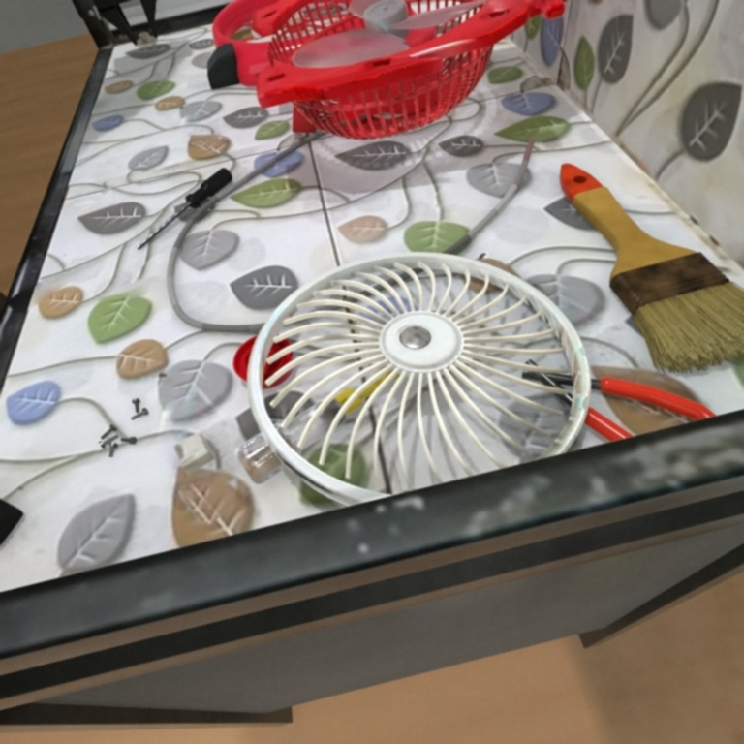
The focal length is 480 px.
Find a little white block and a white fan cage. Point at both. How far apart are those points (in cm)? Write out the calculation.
Little white block: at (187, 456), depth ≈ 27.2 cm
White fan cage: at (416, 354), depth ≈ 26.0 cm
Offset across the image ≈ 14.0 cm
Depth offset = 27.2 − 26.0 = 1.2 cm
Total distance = √(offset across the image² + depth offset²) = √(14.0² + 1.2²) = 14.1 cm
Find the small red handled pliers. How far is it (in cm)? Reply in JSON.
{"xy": [646, 394], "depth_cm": 26.0}
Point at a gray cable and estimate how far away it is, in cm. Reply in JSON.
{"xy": [210, 202], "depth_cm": 42.8}
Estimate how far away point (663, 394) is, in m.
0.26
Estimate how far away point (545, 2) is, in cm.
34.0
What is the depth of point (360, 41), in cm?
41.5
